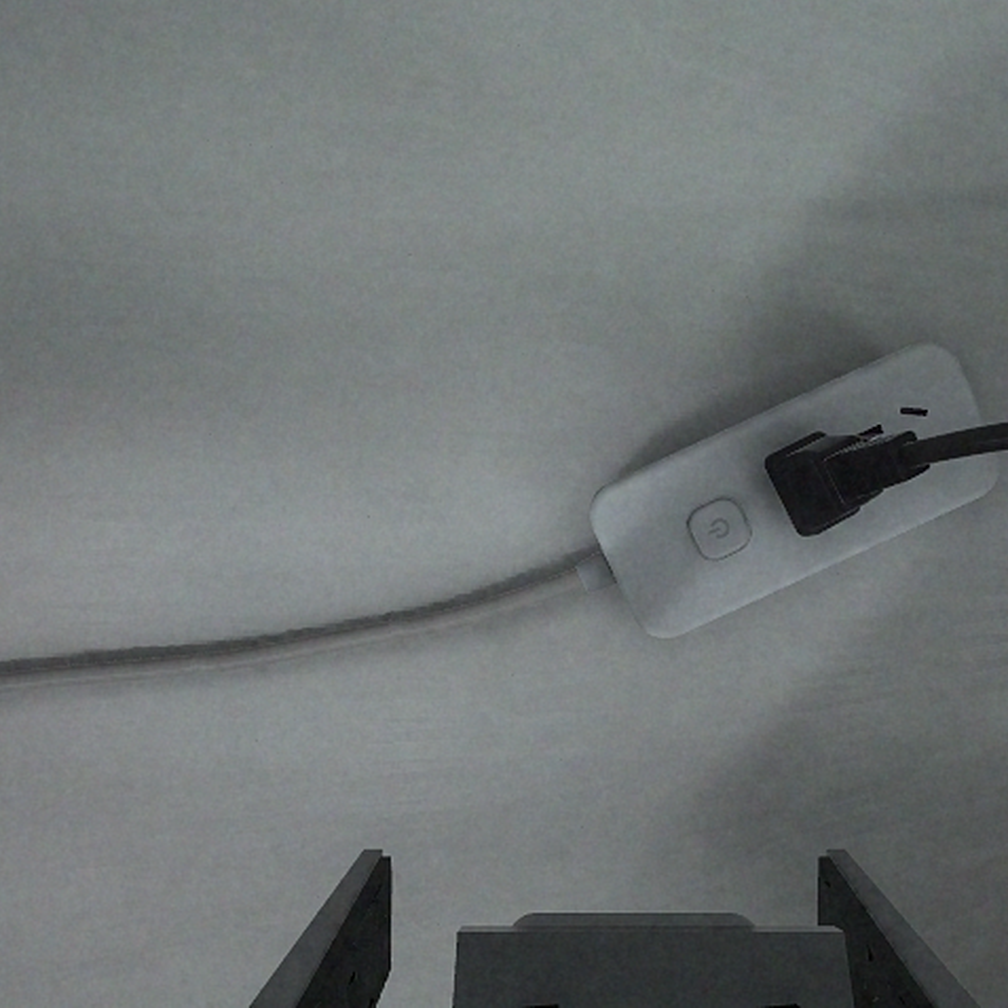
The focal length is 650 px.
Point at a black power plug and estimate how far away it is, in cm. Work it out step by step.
Position in the image: (833, 465)
Edges: (832, 435), (866, 502)
Apparent span = √((866 - 832)² + (502 - 435)²) = 75 px
Physical span ≈ 2.0 cm
Distance = focal length · physical span / apparent span = 650 · 2.0 / 75 = 17.3 cm
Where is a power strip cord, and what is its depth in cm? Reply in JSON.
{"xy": [49, 675], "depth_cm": 20.8}
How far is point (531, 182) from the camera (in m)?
0.212
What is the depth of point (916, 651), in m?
0.220
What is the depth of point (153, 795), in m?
0.217
